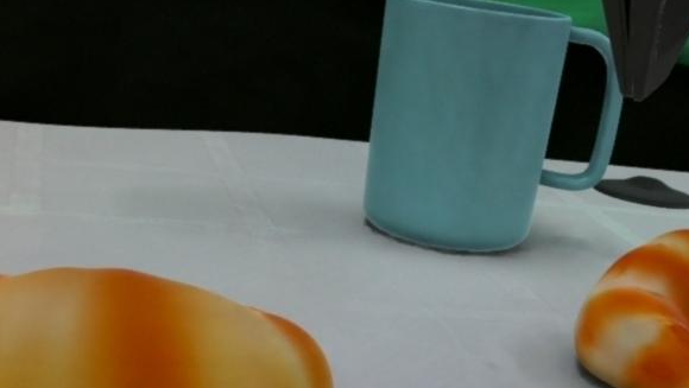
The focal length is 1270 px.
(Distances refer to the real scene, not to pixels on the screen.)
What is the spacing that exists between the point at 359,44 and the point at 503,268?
45.5 cm

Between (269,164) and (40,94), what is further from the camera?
(40,94)

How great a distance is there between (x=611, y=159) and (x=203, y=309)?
0.778m

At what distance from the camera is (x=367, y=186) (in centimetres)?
53.1

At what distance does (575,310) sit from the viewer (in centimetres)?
45.6

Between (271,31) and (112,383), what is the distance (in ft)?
2.265

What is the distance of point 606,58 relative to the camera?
0.527 metres

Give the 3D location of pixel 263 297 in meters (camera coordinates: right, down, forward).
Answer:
(-0.027, 0.034, 0.420)

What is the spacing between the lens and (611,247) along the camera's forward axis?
559mm

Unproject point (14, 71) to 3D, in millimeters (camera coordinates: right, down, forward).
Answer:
(-226, -84, 871)

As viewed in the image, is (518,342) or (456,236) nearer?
(518,342)

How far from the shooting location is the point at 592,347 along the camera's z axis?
0.381 m

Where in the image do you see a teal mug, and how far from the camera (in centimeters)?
(456, 178), 50.2 centimeters

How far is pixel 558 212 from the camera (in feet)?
2.016

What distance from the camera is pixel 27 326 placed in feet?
0.795

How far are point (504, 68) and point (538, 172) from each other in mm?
54

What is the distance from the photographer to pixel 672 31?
0.987 ft

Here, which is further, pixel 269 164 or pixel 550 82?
pixel 269 164
